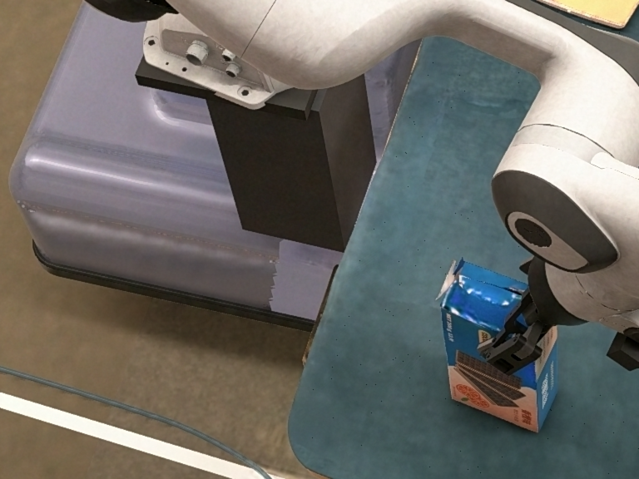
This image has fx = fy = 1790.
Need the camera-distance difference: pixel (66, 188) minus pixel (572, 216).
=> approximately 1.06m
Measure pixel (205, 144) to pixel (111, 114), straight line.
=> approximately 0.14m
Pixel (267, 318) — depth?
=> approximately 2.51m
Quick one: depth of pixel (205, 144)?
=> approximately 2.41m
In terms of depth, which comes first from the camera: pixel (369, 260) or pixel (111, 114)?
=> pixel (369, 260)
